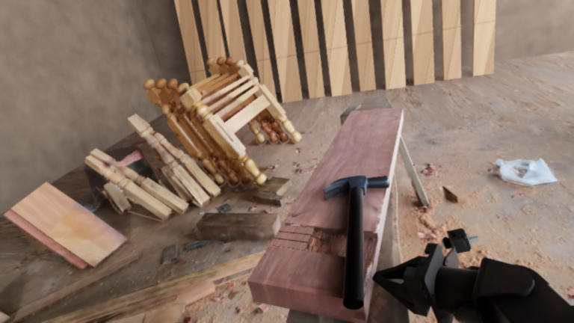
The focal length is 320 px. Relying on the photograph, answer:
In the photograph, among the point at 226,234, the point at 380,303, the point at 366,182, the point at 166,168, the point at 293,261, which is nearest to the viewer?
the point at 380,303

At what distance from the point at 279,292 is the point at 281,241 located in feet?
0.336

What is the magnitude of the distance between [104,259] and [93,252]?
0.199 ft

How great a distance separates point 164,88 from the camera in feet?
5.076

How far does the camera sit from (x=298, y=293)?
1.509ft

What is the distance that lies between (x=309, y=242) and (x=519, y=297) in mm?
303

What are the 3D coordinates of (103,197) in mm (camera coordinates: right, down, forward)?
(-1046, 207, 1804)

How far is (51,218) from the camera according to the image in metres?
1.482

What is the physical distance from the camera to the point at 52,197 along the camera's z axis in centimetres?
157.2

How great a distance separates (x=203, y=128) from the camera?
1600 mm

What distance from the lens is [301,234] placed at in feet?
1.862

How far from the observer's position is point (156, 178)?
6.569 ft

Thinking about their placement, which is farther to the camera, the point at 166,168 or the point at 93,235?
the point at 166,168

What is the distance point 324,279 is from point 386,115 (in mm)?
702

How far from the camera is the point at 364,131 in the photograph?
93.8 cm

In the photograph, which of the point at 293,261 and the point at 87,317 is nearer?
the point at 293,261

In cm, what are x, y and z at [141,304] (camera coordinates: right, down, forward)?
(-49.1, 48.4, 107.0)
